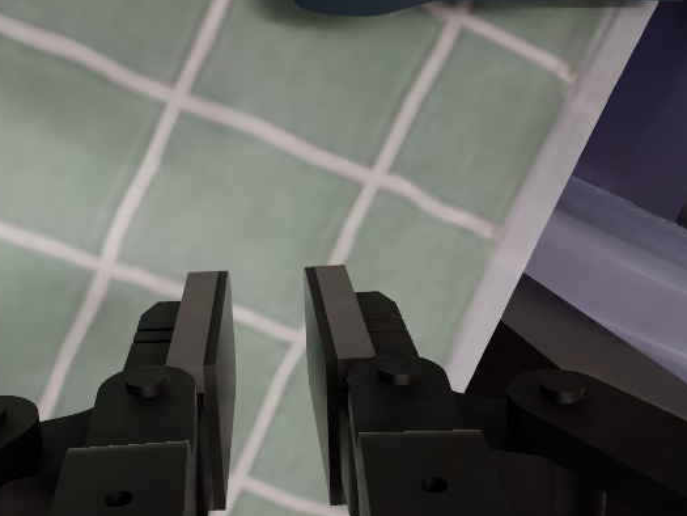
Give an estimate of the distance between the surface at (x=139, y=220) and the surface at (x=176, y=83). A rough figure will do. approximately 3 cm
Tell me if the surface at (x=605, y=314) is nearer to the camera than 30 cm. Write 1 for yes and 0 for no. 0
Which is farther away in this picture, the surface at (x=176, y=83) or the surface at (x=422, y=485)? the surface at (x=176, y=83)
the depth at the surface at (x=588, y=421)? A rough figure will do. approximately 11 cm
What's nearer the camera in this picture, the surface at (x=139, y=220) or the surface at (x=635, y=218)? the surface at (x=139, y=220)
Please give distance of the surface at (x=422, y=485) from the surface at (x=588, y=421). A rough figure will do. approximately 3 cm
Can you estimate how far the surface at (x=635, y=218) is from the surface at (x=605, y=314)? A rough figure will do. approximately 8 cm
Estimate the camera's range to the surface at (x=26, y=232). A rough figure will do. approximately 19 cm
